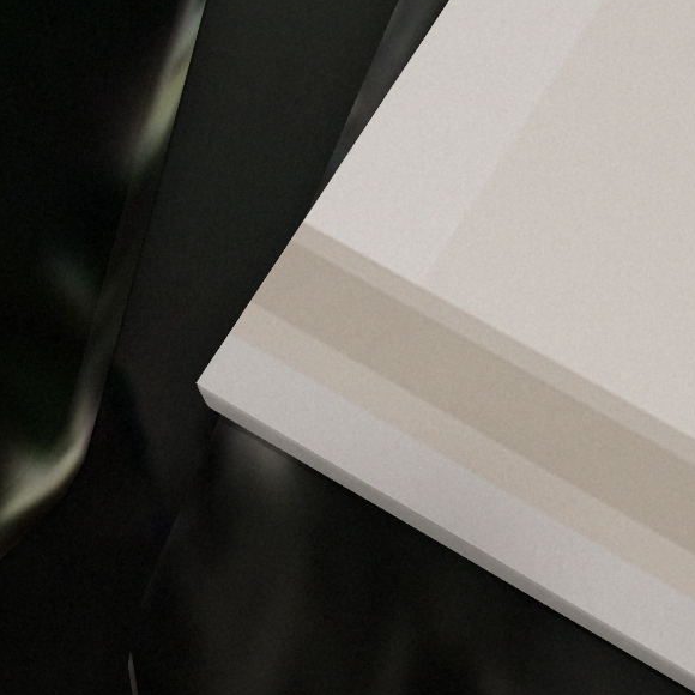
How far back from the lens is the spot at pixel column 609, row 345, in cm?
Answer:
approx. 10.5 cm
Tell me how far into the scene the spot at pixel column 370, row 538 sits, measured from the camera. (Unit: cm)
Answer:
approx. 10.8 cm
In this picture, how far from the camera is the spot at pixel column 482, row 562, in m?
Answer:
approx. 0.103 m
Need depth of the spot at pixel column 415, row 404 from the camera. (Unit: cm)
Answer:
approx. 10.4 cm
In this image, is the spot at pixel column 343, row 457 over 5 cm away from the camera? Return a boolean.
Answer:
true
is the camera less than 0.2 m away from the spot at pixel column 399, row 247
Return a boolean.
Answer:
true
